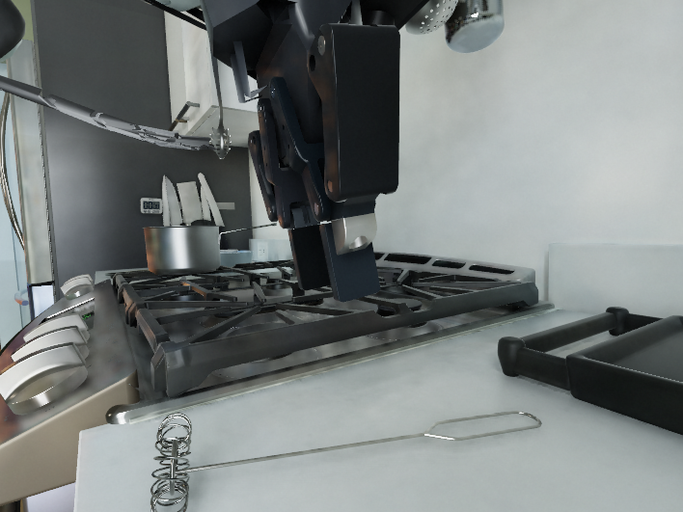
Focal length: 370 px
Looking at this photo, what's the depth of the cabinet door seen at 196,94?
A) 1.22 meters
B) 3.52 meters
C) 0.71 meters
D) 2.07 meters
A
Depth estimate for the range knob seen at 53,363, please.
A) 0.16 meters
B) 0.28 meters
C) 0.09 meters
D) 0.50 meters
B
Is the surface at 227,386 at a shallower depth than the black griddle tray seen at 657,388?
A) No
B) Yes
A
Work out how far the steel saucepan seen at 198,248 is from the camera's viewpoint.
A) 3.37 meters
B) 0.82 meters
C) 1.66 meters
B
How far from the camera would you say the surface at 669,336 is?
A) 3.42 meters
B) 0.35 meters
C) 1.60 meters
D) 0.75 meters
B
